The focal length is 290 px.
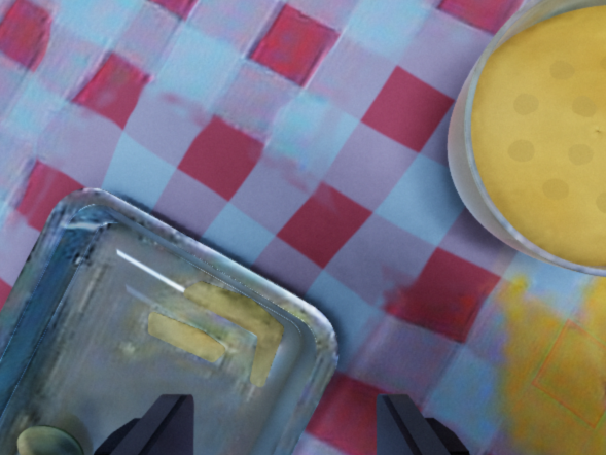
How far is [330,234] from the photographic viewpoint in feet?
0.56

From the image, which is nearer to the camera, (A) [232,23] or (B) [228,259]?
(B) [228,259]

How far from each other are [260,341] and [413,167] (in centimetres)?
13.5

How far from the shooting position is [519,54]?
12.6cm

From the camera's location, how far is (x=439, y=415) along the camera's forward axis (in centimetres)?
16.4

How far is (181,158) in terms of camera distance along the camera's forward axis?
17.9cm

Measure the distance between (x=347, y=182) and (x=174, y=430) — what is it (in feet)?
0.46

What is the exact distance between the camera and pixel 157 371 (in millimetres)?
174

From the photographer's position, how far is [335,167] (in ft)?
0.56

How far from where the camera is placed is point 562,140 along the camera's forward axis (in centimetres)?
12.2

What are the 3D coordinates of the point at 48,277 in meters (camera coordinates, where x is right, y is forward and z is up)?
(-0.152, 0.169, -0.030)

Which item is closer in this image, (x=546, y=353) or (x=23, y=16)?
(x=546, y=353)

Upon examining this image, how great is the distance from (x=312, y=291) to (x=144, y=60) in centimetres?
18.2

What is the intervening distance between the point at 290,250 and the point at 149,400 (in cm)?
12.5

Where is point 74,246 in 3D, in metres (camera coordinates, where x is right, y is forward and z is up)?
(-0.140, 0.174, -0.012)

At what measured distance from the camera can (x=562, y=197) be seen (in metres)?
0.12

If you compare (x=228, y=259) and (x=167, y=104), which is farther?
(x=167, y=104)

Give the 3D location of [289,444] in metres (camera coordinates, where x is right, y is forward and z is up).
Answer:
(-0.007, 0.152, -0.113)

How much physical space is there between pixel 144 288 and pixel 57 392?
87 millimetres

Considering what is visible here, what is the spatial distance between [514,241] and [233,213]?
0.14 meters

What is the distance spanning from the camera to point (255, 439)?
0.17 meters
